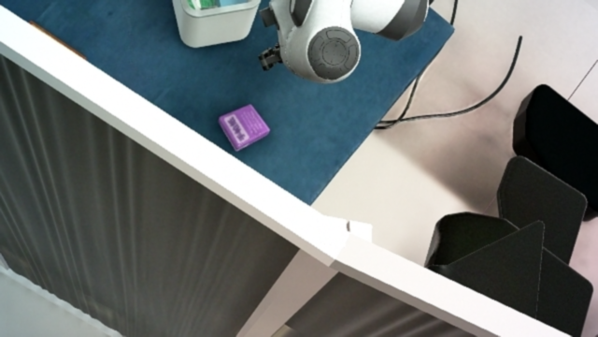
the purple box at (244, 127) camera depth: 1.92 meters
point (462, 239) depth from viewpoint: 2.21 meters
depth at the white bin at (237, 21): 1.88 meters
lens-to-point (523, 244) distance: 2.05 meters
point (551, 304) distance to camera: 2.20 meters
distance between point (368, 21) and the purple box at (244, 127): 0.51 meters
